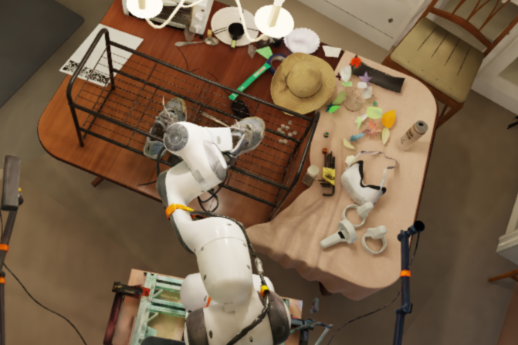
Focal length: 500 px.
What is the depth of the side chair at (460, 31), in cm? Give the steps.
Physical span ≈ 44.0 cm
Endpoints: (428, 6), (488, 53)
Apparent span = sqrt((488 - 428)^2 + (53 - 6)^2) = 76 px
Depth = focal length * physical span / apparent span = 500 * 44.0 / 76 = 289.5 cm
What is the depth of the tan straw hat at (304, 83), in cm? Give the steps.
Physical span ≈ 26.2 cm
Endpoints: (274, 72), (332, 94)
Apparent span = sqrt((332 - 274)^2 + (94 - 72)^2) = 62 px
Depth = focal length * physical span / apparent span = 500 * 26.2 / 62 = 211.3 cm
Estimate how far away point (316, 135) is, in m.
2.119
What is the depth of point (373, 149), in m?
2.130
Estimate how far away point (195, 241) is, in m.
1.056
